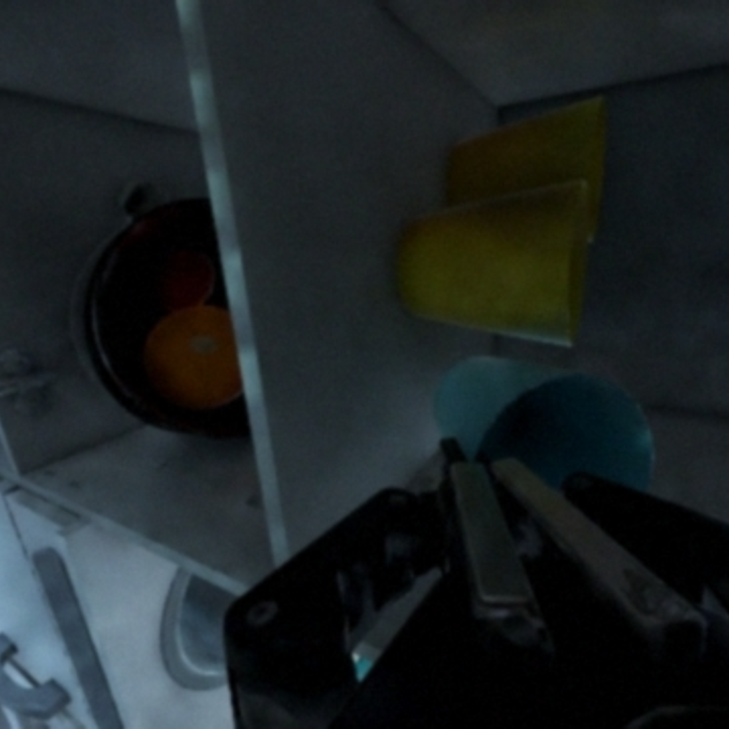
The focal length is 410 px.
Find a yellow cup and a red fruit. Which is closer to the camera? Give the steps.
Yellow cup: pixel (535, 286), depth ≈ 17.1 cm
Red fruit: pixel (193, 284), depth ≈ 28.8 cm
Comparison: 17.1 < 28.8
Closer: yellow cup
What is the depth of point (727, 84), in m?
0.261
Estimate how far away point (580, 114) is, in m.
0.212
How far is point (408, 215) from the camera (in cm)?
21.4
